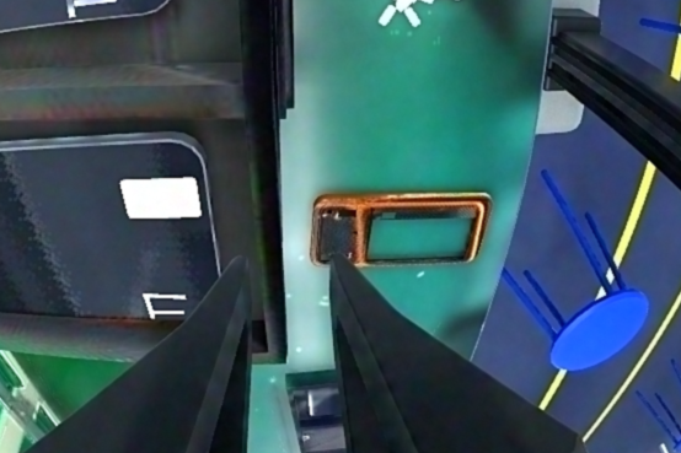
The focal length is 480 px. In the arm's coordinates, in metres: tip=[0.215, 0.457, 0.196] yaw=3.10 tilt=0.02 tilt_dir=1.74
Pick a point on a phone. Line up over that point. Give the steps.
Phone: at (96, 200)
Where the gripper would land: (277, 53)
Error right in the picture ≈ -0.056 m
Error up in the picture ≈ 0.004 m
Picture right, in the arm's axes = (cos(yaw), sin(yaw)) = (cos(3.10), sin(3.10)) = (-0.999, 0.042)
Picture up, in the arm's axes = (-sin(yaw), cos(yaw)) = (-0.042, -0.999)
Move = error right · picture right + error up · picture up = -0.056 · (-0.999, 0.042) + 0.004 · (-0.042, -0.999) = (0.056, -0.006) m
New position = tip + move = (0.215, 0.457) + (0.056, -0.006) = (0.271, 0.451) m
Length of the move = √(0.056² + (-0.006)²) = 0.056 m
Already lined up (within 0.02 m)? 0.056 ≥ 0.02, so no
